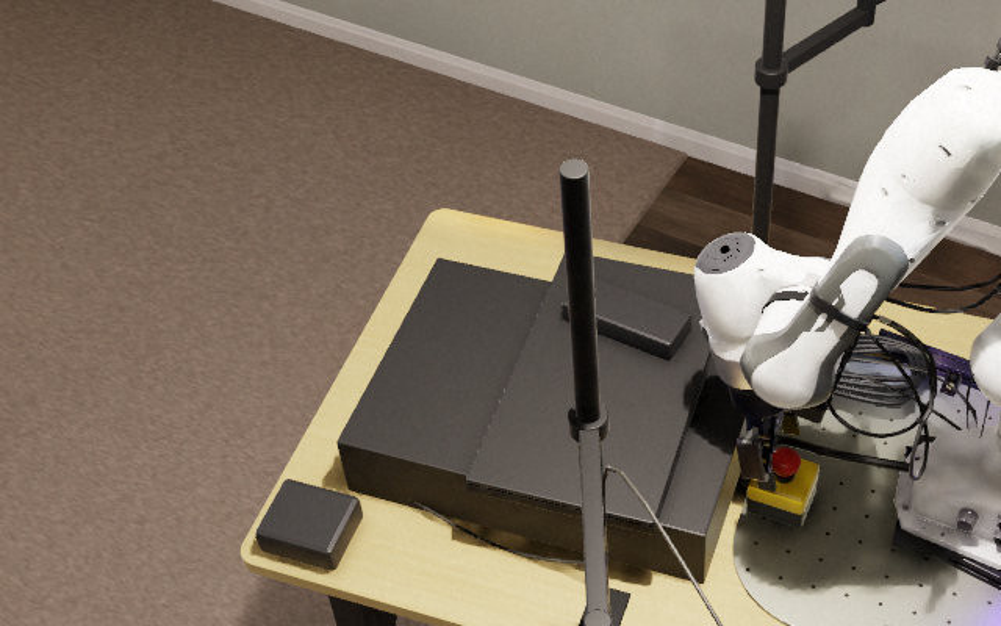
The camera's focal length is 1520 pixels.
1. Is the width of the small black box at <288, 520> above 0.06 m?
Yep
